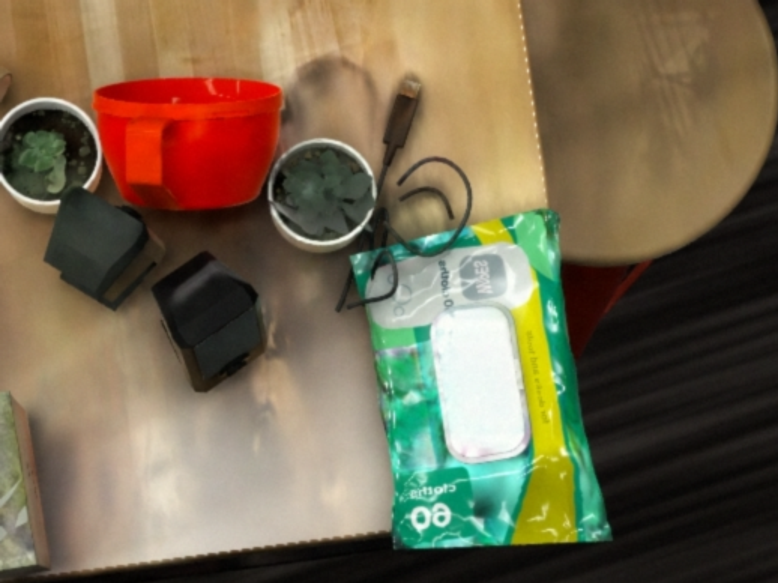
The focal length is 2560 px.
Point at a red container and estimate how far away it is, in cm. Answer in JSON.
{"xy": [202, 119], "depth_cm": 181.1}
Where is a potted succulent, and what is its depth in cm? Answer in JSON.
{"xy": [316, 199], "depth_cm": 189.2}
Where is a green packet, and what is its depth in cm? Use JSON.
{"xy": [506, 392], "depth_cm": 190.3}
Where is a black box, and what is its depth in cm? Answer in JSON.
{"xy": [98, 260], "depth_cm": 177.0}
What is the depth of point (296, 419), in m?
1.929
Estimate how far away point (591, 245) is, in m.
2.296
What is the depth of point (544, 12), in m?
2.314
